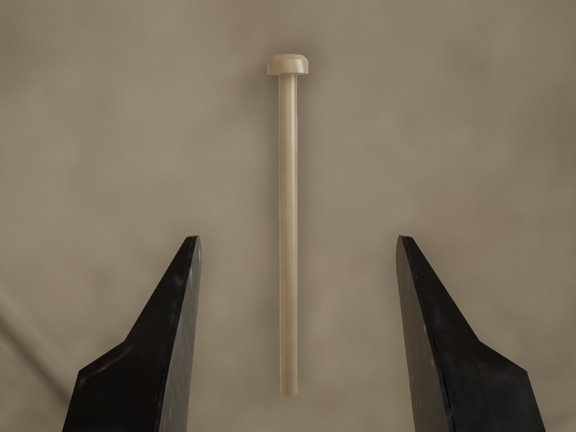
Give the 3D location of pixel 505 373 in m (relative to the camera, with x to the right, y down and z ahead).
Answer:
(0.029, 0.021, 0.086)

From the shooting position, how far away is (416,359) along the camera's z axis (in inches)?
3.96

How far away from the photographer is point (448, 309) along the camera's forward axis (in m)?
0.098

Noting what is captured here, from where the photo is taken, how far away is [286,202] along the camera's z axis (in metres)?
0.130

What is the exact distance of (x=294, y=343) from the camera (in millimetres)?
135

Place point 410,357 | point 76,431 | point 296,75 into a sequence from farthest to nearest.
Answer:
1. point 296,75
2. point 410,357
3. point 76,431

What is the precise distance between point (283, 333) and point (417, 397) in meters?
0.040

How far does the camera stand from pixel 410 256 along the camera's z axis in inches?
4.28

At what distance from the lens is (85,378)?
0.086 metres

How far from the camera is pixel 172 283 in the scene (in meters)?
0.103

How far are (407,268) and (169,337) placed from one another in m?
0.041

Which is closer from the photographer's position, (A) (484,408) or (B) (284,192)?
(A) (484,408)

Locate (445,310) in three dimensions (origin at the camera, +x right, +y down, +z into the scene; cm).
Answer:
(2.4, 1.4, 9.7)

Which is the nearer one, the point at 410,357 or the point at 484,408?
the point at 484,408

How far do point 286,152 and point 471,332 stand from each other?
53mm

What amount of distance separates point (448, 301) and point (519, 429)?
0.92 inches

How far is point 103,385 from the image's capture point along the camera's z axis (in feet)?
0.279
